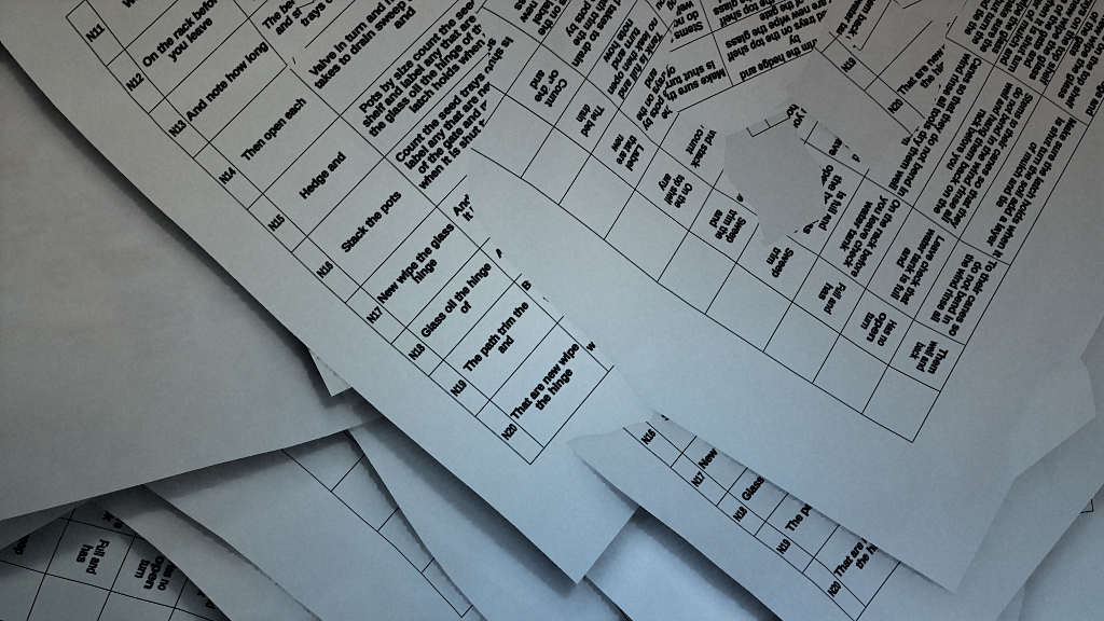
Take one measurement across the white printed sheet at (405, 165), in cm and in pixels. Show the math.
Actual size ≈ 8.4 cm
Endpoints: (269, 312), (489, 77)
Size in pixels = √((489 − 269)² + (312 − 77)²) = 322 px
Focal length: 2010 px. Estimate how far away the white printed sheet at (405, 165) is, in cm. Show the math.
Distance = focal length × actual size ÷ size in pixels = 2010 × 8.4 ÷ 322 = 52.4 cm
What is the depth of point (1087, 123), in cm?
54.9
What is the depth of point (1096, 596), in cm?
53.2
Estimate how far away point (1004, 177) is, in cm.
54.3
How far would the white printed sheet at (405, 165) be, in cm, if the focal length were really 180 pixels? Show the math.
Distance = focal length × actual size ÷ size in pixels = 180 × 8.4 ÷ 322 = 4.7 cm
